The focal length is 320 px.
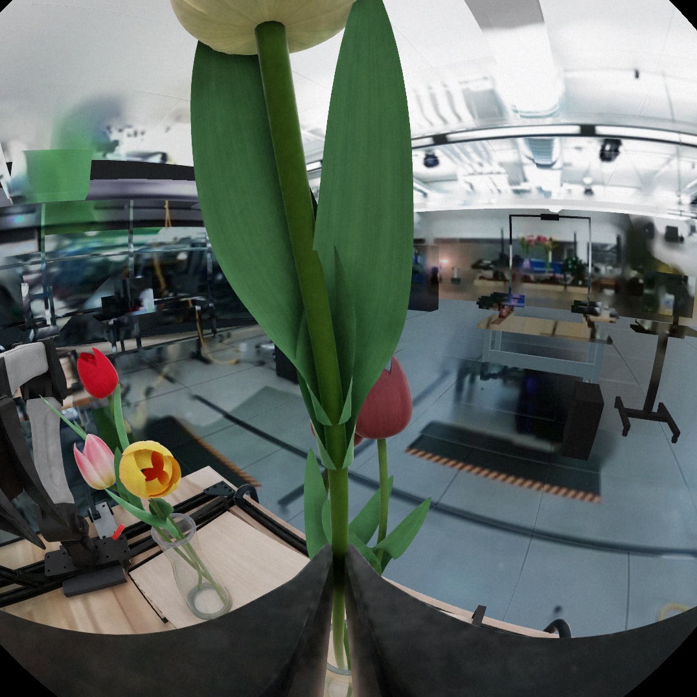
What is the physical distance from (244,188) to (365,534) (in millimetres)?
211

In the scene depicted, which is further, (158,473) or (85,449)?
(85,449)

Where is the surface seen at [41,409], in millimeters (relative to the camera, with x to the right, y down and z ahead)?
(-549, 123, 379)

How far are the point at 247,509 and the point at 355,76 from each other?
74.0 centimetres

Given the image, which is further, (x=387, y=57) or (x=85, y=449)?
(x=85, y=449)

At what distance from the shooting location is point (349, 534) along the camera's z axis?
163 mm

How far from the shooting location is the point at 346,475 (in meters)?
0.07

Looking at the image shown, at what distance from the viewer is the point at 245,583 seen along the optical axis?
0.32m

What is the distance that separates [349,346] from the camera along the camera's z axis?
0.06 m

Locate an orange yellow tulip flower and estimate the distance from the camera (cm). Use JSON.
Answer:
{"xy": [144, 462], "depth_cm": 13.2}

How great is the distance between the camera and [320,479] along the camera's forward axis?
0.17 meters

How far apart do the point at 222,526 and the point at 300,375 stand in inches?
18.97

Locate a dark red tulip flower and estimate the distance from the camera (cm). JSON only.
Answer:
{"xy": [384, 397], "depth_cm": 15.1}

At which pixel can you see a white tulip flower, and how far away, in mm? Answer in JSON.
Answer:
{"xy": [266, 11], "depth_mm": 25}

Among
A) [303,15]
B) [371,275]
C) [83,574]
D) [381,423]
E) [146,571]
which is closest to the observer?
[303,15]

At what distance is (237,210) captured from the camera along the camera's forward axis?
0.05m

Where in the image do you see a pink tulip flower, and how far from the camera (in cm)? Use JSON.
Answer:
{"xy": [91, 464], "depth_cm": 18.3}

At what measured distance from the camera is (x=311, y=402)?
0.07 meters

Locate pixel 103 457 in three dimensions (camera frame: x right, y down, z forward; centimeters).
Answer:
(-19.4, 9.0, 19.4)

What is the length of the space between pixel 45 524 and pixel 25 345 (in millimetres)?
306

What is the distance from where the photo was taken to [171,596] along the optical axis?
10.78 inches
